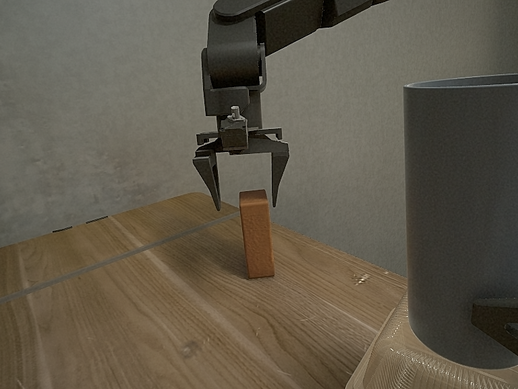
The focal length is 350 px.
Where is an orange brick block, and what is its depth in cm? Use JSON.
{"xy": [260, 239], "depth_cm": 45.6}
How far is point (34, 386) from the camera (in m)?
0.335
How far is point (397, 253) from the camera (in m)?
1.563
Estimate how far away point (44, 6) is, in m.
0.643
